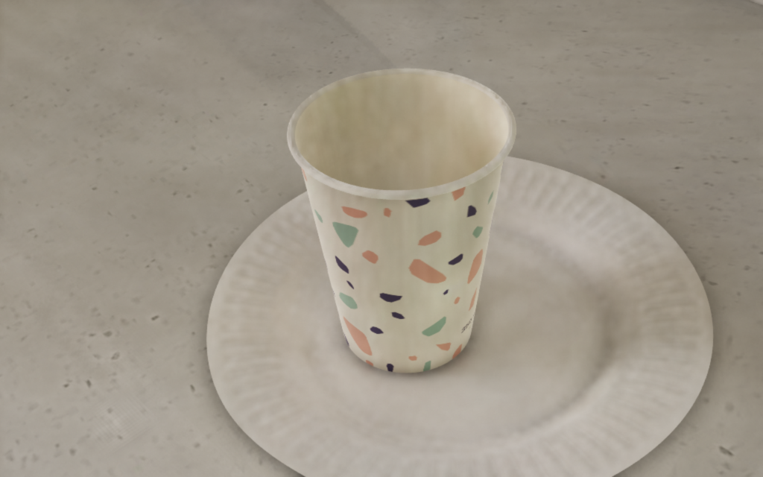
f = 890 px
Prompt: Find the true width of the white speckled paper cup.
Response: 74mm

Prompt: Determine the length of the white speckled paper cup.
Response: 126mm

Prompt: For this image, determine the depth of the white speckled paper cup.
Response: 357mm

